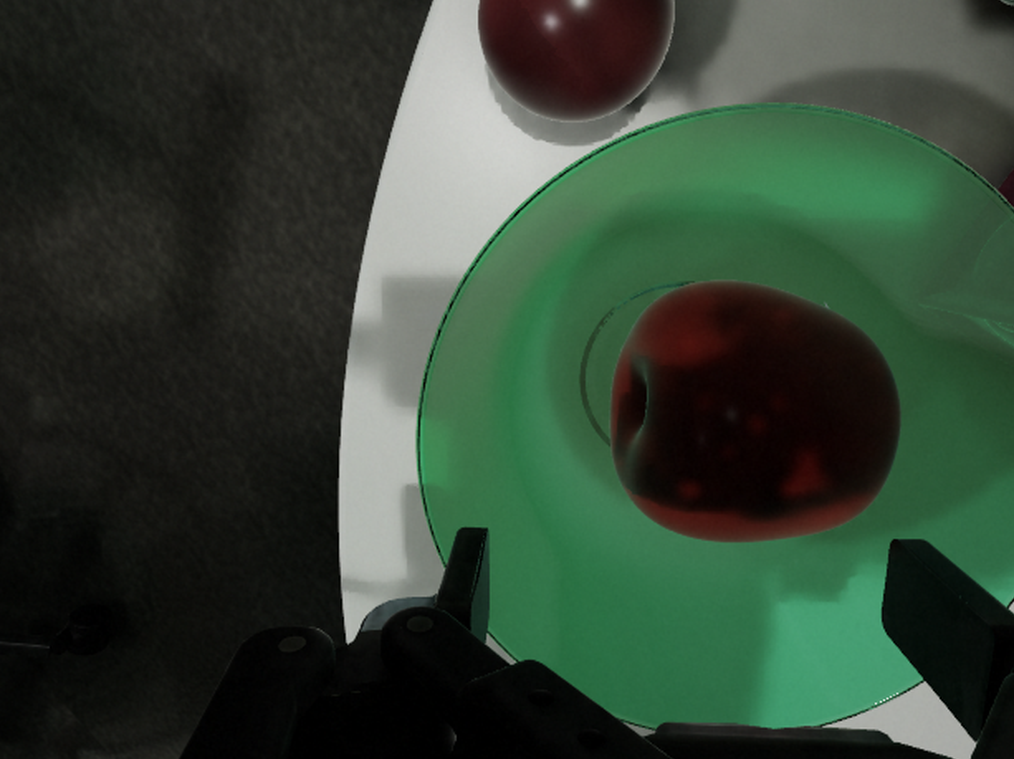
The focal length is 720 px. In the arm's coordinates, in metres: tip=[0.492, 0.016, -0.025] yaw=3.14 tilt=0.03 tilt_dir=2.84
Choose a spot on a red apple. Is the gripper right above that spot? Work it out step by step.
Red apple: pixel (774, 382)
Spot straight below the gripper: (656, 509)
Error right in the image ≈ 0.025 m
Error up in the image ≈ 0.037 m
Image right, in the arm's axes = (cos(yaw), sin(yaw)) = (cos(3.14), sin(3.14)) = (-1.000, 0.002)
Image up, in the arm's axes = (-sin(yaw), cos(yaw)) = (-0.002, -1.000)
Move = error right * image right + error up * image up = 0.025 * (-1.000, 0.002) + 0.037 * (-0.002, -1.000) = (-0.025, -0.037) m
New position = tip + move = (0.492, 0.016) + (-0.025, -0.037) = (0.467, -0.021) m
Length of the move = sqrt((-0.025)^2 + (-0.037)^2) = 0.045 m
Lined up (within 0.02 m)? 0.045 >= 0.02, so no
